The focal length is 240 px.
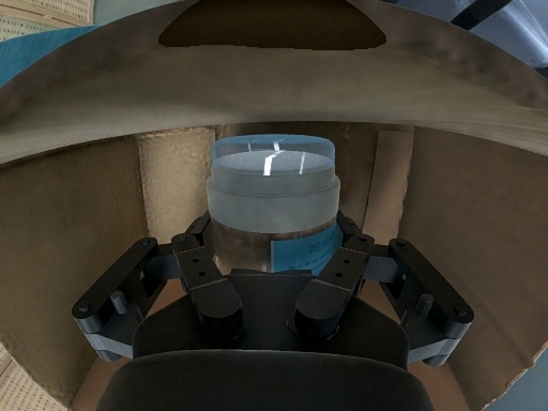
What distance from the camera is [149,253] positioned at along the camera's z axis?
96mm

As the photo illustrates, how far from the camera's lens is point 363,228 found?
0.595 ft

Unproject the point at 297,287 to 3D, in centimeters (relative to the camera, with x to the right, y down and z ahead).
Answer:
(0.8, 2.8, 7.8)

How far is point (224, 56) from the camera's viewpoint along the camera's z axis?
0.64 inches

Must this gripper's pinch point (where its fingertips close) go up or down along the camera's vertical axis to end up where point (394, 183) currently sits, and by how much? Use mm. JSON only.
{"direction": "up", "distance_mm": 28}

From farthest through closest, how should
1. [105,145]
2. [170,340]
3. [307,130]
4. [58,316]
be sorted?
[307,130], [105,145], [58,316], [170,340]

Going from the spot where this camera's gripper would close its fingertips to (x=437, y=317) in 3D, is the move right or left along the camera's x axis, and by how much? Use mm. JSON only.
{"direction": "right", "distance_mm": 55}

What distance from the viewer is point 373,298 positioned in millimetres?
158

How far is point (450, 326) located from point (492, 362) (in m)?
0.068

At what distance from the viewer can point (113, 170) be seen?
0.442 feet

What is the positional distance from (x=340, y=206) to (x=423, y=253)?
0.243ft

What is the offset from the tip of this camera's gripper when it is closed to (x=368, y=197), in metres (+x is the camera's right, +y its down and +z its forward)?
(0.073, -0.018, 0.019)

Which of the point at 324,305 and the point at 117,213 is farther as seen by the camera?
the point at 117,213

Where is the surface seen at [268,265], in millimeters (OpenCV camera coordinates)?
(-3, 28, 108)

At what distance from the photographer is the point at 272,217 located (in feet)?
0.322

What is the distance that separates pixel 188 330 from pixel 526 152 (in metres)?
0.149

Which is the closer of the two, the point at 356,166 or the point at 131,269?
the point at 131,269

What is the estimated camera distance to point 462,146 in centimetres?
10.7

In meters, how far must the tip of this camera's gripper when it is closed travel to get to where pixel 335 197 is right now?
0.054

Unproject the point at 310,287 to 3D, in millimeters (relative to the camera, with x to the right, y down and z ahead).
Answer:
(11, 24, 65)

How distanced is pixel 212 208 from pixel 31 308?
110 mm

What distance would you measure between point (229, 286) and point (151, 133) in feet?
0.478

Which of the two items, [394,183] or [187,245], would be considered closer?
[187,245]

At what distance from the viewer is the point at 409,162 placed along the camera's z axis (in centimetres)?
16.5

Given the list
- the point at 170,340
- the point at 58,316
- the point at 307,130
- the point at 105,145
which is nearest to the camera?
the point at 170,340

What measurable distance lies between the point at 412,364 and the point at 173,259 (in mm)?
144

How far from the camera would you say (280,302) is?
0.233 feet
